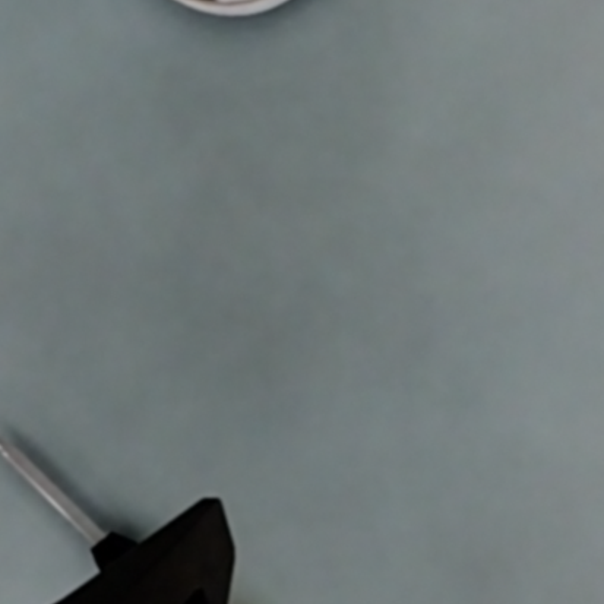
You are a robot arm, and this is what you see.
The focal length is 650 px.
I'd like to know the distance between the point at (91, 492) and the point at (113, 165). [cm] A rough figure will do. Answer in a sentence.
The point at (91, 492) and the point at (113, 165) are 11 cm apart.
I'd like to know the distance between the point at (225, 342) and the point at (310, 344). [cm] A rough figure will do. Answer in a sentence.
The point at (225, 342) and the point at (310, 344) are 3 cm apart.
I'd like to know the distance between the point at (250, 220) and the point at (282, 411). [cm] A rough figure will do. Answer in a sentence.
The point at (250, 220) and the point at (282, 411) are 6 cm apart.
What depth would a depth sensor at the camera report for the point at (91, 492), in cm? A rough figure will do. Answer in a sentence.
Along the camera's viewing axis, the point at (91, 492) is 24 cm out.
I'd like the distance from the camera to the point at (250, 220). [cm] A rough figure will do. Answer in a sentence.
The image puts the point at (250, 220) at a depth of 22 cm.
How far back from the lens is the point at (310, 344), in cm? A rough figure will do. Answer in a sentence.
The distance between the camera and the point at (310, 344) comes out to 22 cm.
please estimate depth for the point at (225, 342)
[cm] A rough figure will do. Answer in a sentence.
Seen from the camera, the point at (225, 342) lies at a depth of 23 cm.
